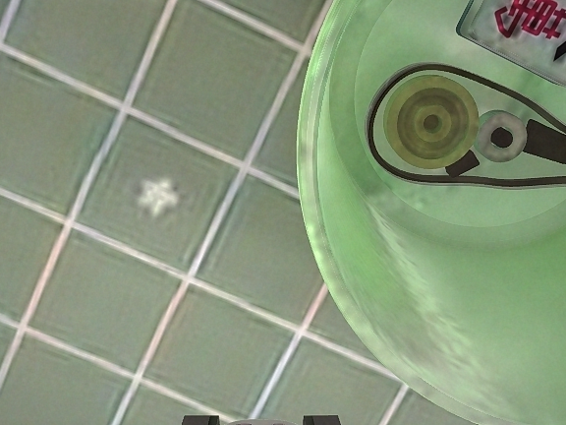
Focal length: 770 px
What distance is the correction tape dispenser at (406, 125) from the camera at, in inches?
11 inches
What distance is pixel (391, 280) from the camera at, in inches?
9 inches
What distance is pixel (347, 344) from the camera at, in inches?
12 inches
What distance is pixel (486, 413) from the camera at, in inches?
8 inches
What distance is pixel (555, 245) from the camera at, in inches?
11 inches
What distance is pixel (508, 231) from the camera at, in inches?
12 inches
